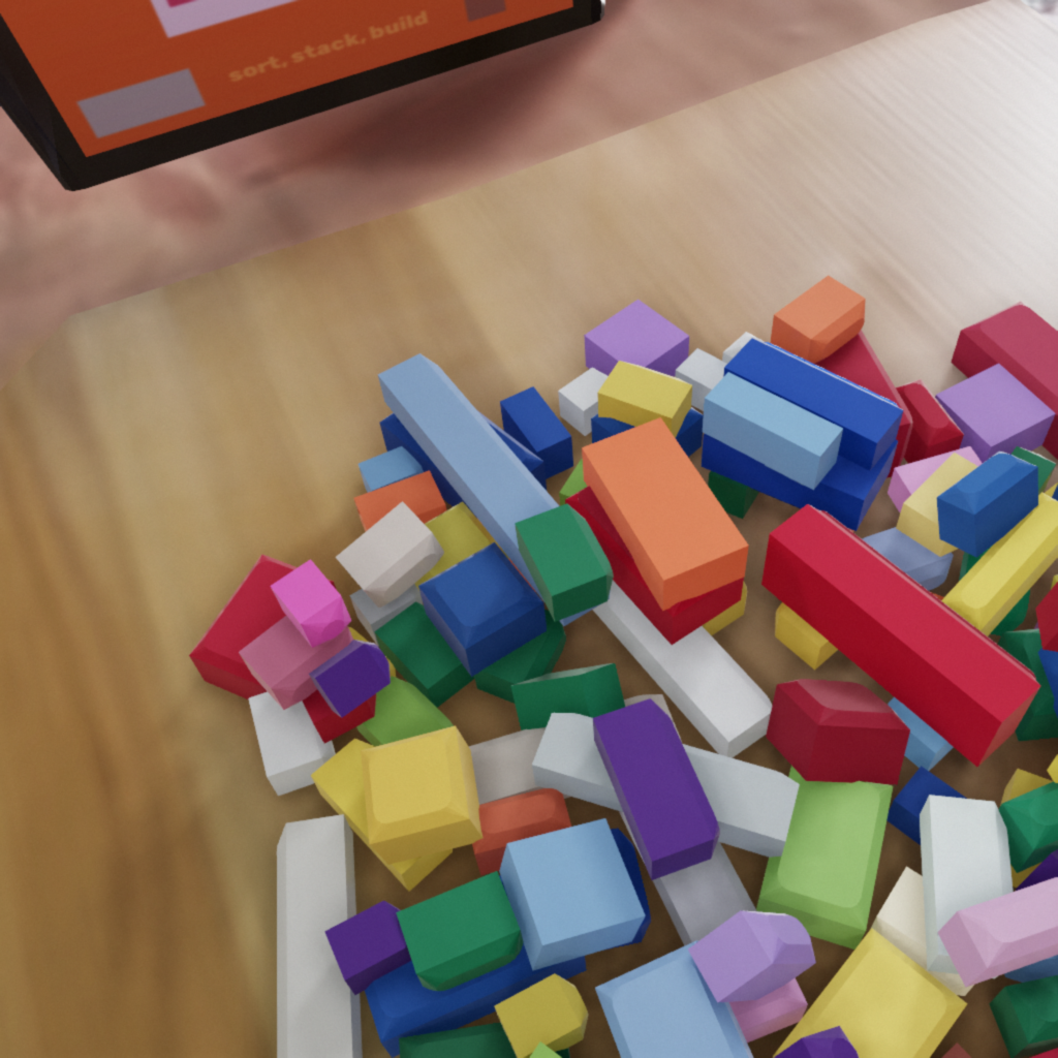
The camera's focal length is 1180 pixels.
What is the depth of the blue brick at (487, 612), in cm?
21.6
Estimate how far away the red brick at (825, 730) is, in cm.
19.1
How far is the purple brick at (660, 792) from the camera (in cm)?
17.2
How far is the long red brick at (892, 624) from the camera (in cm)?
18.5
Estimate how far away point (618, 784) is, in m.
0.178
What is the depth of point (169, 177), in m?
0.328
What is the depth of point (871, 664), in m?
0.200
